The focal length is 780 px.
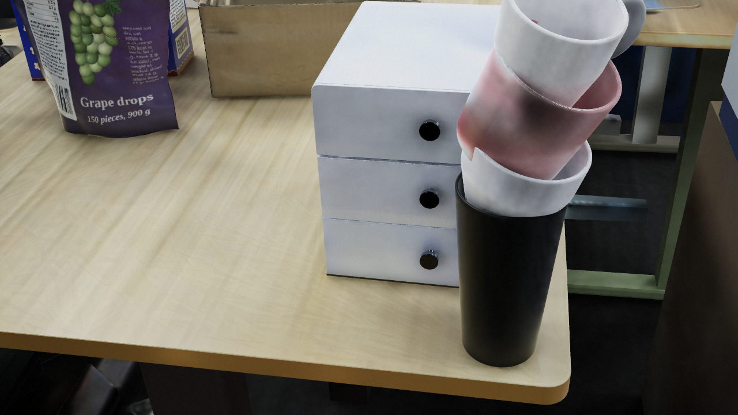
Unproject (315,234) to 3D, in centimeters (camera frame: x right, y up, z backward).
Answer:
(-4.5, -2.2, -65.8)

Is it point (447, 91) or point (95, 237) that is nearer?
point (447, 91)

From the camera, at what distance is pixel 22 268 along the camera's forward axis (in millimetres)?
634

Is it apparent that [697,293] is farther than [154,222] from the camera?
Yes

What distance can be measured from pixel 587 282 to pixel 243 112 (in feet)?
4.01

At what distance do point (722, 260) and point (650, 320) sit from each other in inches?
28.44

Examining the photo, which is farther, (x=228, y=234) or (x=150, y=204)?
(x=150, y=204)

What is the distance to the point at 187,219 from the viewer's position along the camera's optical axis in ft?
2.24

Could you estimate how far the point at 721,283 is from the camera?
111.0 centimetres

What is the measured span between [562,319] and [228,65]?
1.561ft

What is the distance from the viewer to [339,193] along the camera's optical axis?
56.5 centimetres

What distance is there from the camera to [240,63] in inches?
33.60

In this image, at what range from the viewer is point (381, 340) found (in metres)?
0.55

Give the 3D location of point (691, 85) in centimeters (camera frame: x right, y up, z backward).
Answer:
(64.2, 24.4, -156.5)

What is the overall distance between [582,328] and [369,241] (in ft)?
4.33

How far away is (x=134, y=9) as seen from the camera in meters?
0.75

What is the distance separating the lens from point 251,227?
669mm
